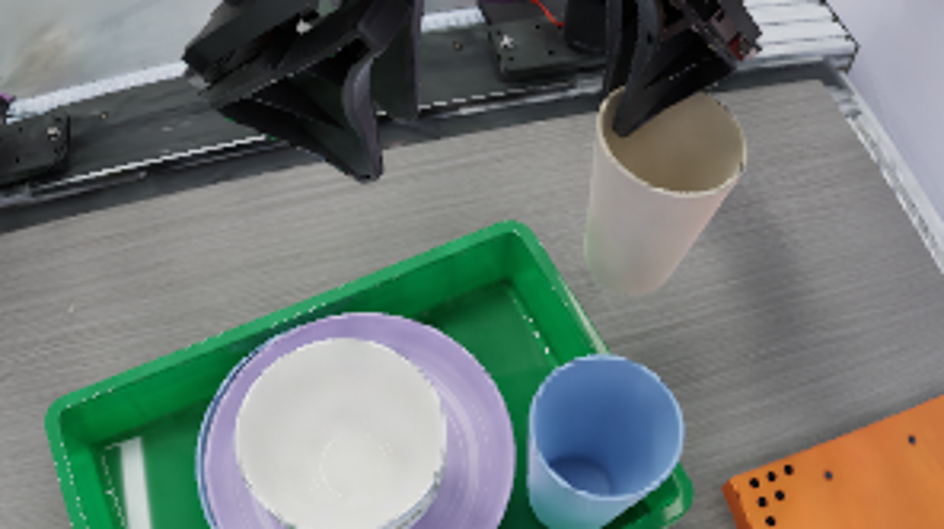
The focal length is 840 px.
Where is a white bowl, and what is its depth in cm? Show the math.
Pixel: (310, 425)
Endpoints: (236, 439), (446, 439)
Span in the image = 446 - 236 = 210 px
Real span ≈ 12.1 cm
Distance from the camera = focal length × real span / span in the image = 840 × 12.1 / 210 = 48.4 cm
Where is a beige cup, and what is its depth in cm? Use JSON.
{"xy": [687, 138], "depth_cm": 48.7}
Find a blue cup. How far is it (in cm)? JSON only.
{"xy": [617, 444], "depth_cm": 52.7}
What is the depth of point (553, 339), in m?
0.606
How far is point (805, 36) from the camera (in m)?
0.808
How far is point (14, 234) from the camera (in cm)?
69.4
